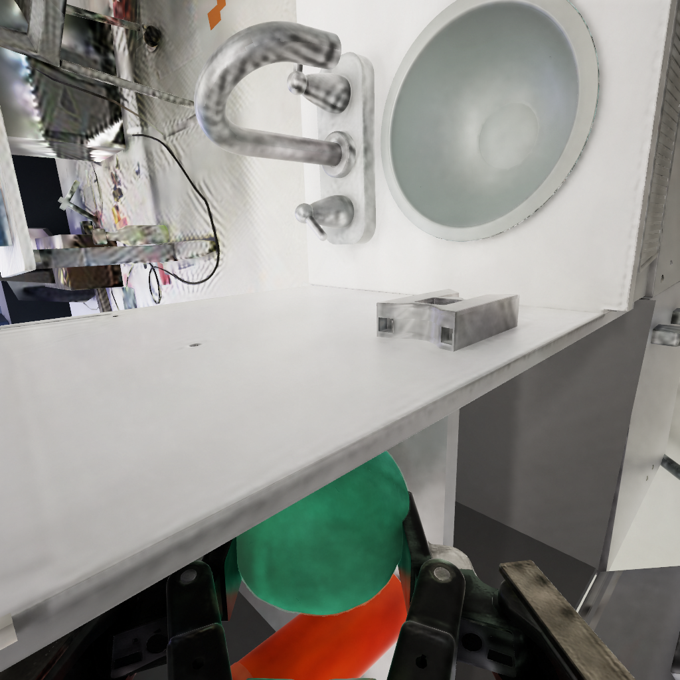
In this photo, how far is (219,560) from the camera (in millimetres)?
122

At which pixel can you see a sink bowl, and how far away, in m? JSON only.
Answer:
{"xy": [505, 141], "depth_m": 0.345}

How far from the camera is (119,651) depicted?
10.4 centimetres

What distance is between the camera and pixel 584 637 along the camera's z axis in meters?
0.091

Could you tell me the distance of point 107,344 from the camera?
0.719 ft

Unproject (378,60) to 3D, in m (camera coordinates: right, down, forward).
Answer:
(0.032, -0.233, 0.346)

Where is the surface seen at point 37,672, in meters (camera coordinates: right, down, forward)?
(-0.061, 0.067, 0.084)

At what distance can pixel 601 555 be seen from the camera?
377 mm

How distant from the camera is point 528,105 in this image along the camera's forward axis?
328 millimetres

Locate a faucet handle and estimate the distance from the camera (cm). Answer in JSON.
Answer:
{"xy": [312, 87], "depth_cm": 33.6}

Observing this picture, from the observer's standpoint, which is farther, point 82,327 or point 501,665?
point 82,327

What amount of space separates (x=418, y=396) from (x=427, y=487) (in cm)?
6.7

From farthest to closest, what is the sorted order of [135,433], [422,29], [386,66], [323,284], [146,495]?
[323,284]
[386,66]
[422,29]
[135,433]
[146,495]

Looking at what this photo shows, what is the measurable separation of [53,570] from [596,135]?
315mm

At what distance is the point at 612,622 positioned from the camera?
0.309 metres

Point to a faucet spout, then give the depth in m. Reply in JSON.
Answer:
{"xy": [218, 80], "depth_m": 0.240}

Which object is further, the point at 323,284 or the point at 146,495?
the point at 323,284

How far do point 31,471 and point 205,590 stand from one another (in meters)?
0.052

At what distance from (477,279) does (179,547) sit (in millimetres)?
292

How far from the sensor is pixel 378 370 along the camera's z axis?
0.166 m
